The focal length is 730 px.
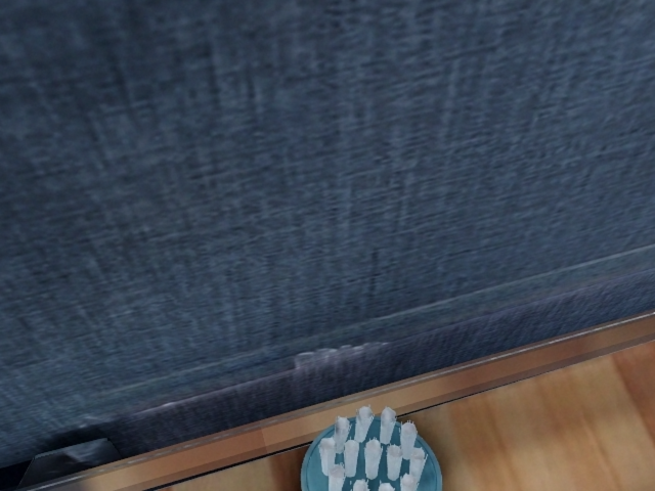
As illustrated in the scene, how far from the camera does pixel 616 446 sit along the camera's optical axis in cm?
23.3

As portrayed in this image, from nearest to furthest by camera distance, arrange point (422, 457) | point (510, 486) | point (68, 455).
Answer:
point (422, 457)
point (510, 486)
point (68, 455)

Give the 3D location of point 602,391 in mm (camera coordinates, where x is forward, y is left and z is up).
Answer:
(242, -91, -48)

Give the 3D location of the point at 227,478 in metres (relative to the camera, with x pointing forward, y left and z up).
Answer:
(0.227, 0.031, -0.072)

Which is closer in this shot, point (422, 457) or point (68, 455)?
point (422, 457)

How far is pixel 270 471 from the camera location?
8.99 inches

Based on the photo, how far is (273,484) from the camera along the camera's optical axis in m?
0.226

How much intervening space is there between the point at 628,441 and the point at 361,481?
0.309ft

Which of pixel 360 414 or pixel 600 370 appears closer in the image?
pixel 360 414

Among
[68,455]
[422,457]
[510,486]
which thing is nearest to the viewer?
[422,457]

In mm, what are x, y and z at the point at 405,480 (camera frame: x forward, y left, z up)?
(199, -21, -64)

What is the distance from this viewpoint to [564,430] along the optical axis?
236mm

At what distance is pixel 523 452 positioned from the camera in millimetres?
232

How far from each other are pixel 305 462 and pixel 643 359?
12.0 centimetres

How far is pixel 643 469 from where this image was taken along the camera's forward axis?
0.230m

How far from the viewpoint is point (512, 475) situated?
229 mm

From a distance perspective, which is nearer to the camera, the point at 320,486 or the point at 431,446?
the point at 320,486

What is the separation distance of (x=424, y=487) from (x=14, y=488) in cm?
16.2

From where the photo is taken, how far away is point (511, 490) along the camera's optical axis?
0.226 meters

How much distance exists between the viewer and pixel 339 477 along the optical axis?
20.0cm

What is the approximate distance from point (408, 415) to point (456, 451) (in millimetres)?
19

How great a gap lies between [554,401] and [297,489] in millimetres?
88
